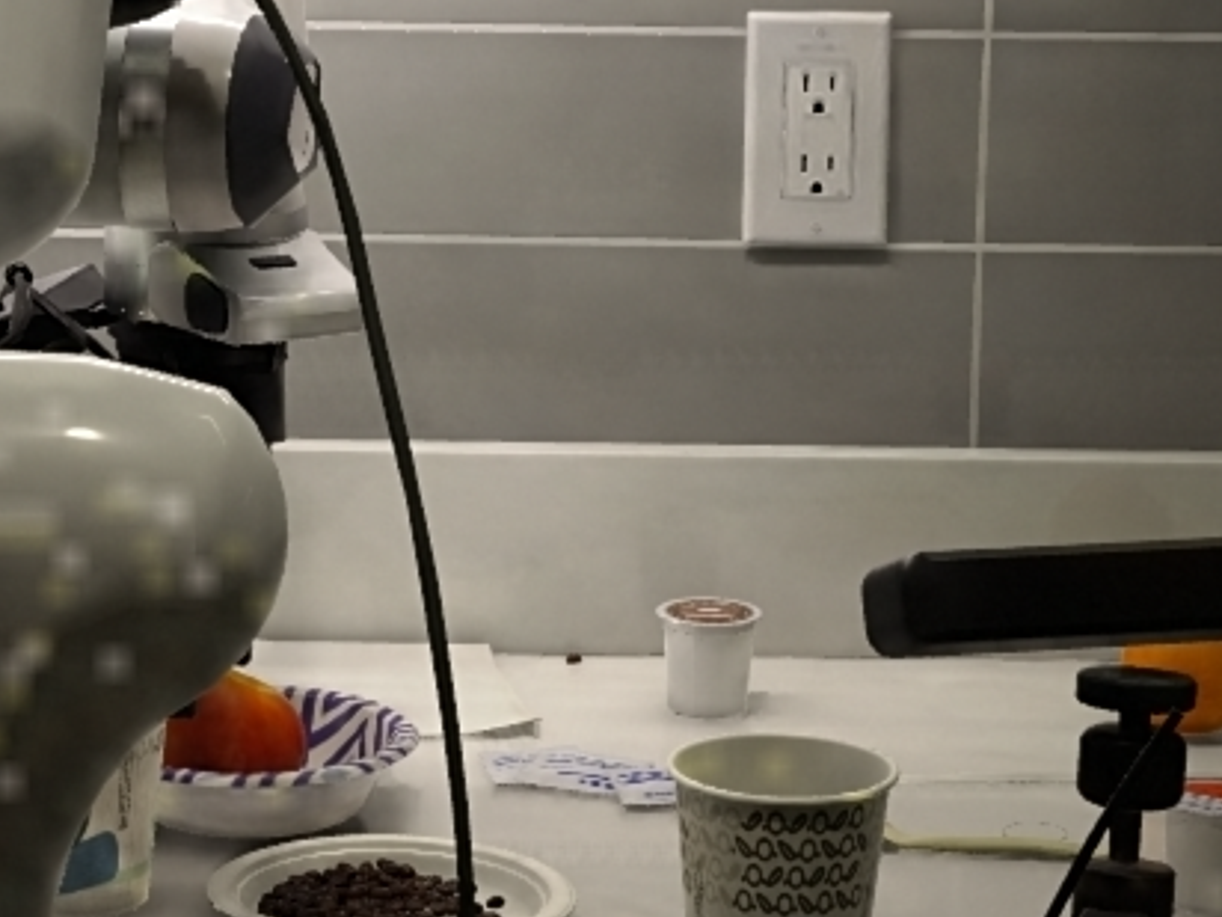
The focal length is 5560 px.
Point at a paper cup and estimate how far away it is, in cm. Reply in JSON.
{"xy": [754, 865], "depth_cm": 209.7}
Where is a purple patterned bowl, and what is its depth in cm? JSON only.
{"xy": [286, 799], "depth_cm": 239.1}
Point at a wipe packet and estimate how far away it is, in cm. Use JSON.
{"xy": [570, 773], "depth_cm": 249.8}
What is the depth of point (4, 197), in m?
1.74
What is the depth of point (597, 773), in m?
2.50
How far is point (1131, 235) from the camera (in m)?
2.68
